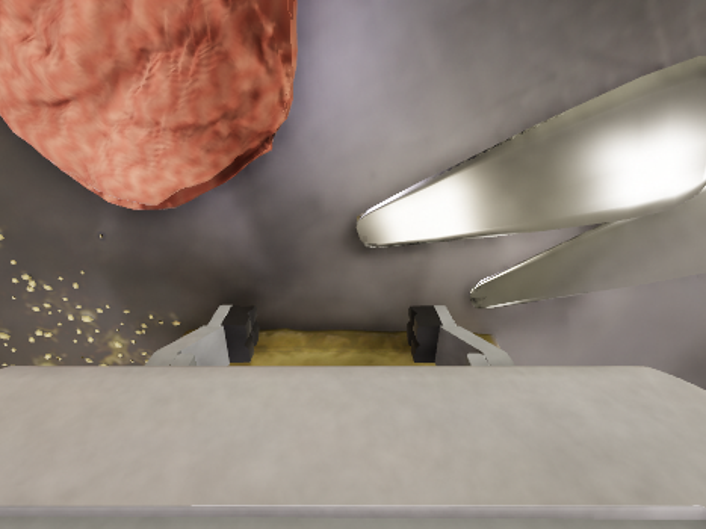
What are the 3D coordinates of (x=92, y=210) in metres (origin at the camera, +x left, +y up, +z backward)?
(0.099, 0.021, -0.124)

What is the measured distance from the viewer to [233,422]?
0.08 metres

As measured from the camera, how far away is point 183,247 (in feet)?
0.44

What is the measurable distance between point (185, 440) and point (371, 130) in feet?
0.33

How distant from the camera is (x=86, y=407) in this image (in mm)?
78

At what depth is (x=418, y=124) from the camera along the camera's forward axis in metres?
0.11

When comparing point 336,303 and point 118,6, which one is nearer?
point 118,6

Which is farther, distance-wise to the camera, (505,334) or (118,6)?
(505,334)

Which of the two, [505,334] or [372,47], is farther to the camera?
[505,334]

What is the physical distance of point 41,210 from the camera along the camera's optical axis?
4.84 inches

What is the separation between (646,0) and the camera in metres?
0.10

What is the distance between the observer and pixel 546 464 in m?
0.07

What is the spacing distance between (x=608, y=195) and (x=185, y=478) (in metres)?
0.15

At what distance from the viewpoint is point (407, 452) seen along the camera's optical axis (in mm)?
72

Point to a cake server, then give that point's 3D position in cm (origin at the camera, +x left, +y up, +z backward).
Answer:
[643,130], at (-9.6, 4.4, -11.5)

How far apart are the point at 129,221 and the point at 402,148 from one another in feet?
0.35

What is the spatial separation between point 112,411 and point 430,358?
104mm

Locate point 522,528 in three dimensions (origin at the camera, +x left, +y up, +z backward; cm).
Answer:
(-3.0, -4.7, -6.2)
